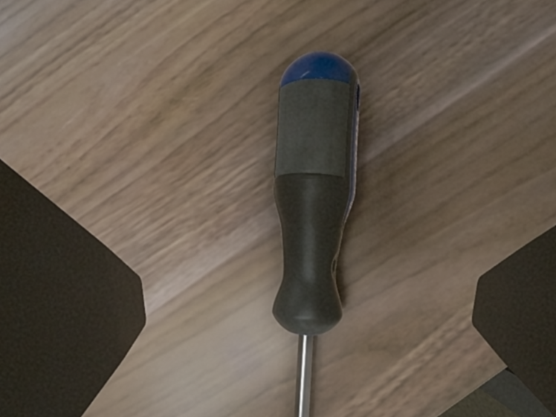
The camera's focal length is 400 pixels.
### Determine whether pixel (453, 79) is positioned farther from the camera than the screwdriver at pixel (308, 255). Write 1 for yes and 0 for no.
1

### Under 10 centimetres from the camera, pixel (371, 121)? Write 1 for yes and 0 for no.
0

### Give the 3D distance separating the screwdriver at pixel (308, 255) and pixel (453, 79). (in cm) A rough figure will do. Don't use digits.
Eleven centimetres.

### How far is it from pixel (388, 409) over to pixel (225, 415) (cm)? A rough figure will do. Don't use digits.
Seven centimetres.

